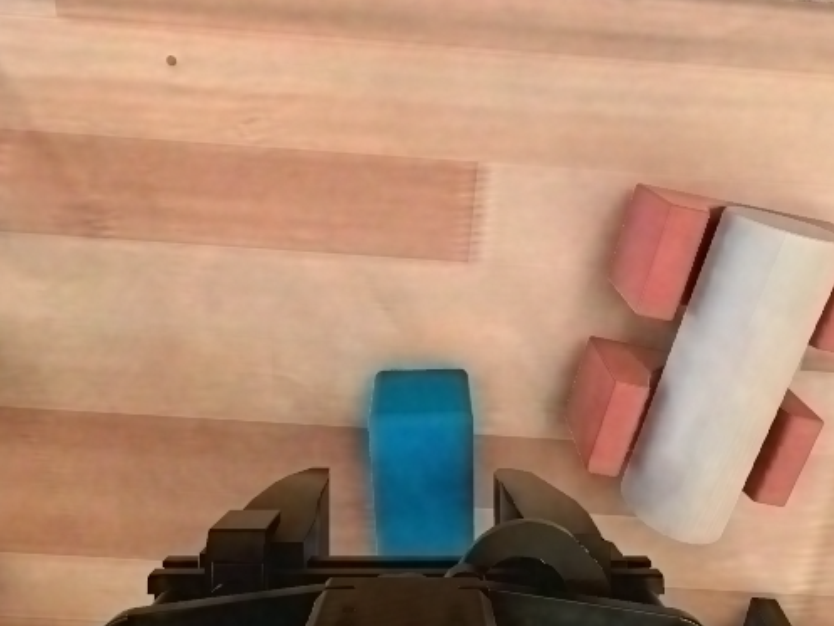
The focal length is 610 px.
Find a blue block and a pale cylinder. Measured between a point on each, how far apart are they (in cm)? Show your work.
Blue block: pixel (435, 490), depth: about 17.5 cm
Pale cylinder: pixel (776, 306), depth: about 14.5 cm
Gap in the image plane: about 9.8 cm
Depth gap = 17.5 - 14.5 = 3.0 cm
Total distance = sqrt(gap in the image plane^2 + depth gap^2) = sqrt(9.8^2 + 3.0^2) = 10.2 cm
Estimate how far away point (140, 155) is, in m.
0.174
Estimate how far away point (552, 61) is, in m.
0.166
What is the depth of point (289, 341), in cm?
19.2
